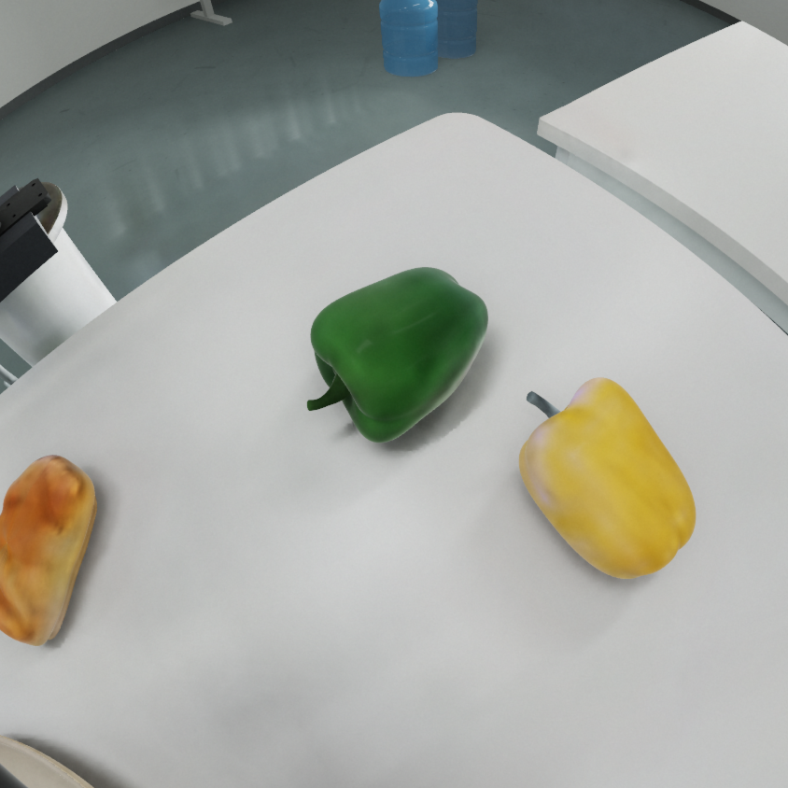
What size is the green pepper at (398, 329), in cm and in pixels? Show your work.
True span ~ 8.8 cm
Opposite edges: (353, 421), (430, 267)
Apparent span = sqrt((430 - 353)**2 + (421 - 267)**2) = 172 px
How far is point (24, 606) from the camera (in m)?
0.193
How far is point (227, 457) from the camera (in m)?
0.263
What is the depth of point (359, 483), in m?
0.250
